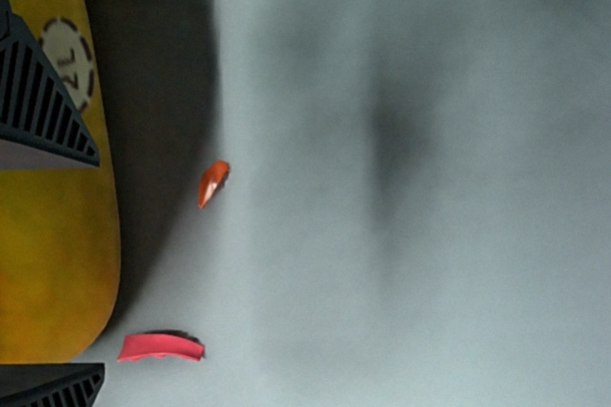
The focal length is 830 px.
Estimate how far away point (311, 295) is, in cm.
29.0
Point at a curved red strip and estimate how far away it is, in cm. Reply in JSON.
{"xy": [139, 344], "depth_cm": 30.1}
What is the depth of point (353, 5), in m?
0.287
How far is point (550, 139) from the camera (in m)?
0.271
